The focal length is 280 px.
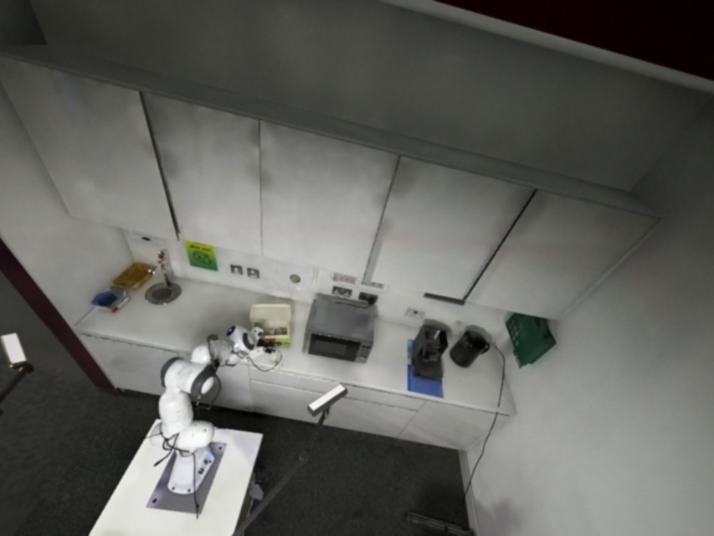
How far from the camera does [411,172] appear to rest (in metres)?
1.220

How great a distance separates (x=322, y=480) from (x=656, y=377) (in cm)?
215.1

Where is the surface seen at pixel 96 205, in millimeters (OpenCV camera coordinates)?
(-1354, -324, 1502)

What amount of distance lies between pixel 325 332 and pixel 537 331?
132.4cm

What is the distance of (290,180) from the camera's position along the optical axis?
131.4cm

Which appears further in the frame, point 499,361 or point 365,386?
point 499,361

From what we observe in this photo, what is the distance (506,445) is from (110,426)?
290.0cm

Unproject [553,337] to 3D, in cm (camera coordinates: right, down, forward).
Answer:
(121.9, 42.8, 174.6)

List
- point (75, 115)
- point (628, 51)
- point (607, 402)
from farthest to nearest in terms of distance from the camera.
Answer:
1. point (607, 402)
2. point (75, 115)
3. point (628, 51)

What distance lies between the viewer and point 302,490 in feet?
6.901

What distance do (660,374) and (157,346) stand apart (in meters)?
2.577

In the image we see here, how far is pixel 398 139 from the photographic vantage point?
1316 millimetres

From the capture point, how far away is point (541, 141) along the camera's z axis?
53.33 inches

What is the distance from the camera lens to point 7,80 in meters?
1.161

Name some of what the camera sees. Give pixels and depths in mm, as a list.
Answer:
- wall cupboard door (308, 199): 1367 mm
- drawer (356, 389): 1917 mm
- grey microwave (353, 327): 1860 mm

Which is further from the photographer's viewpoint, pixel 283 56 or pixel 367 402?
pixel 367 402

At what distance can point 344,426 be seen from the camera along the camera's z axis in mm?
2333

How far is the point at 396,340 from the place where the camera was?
2.166 metres
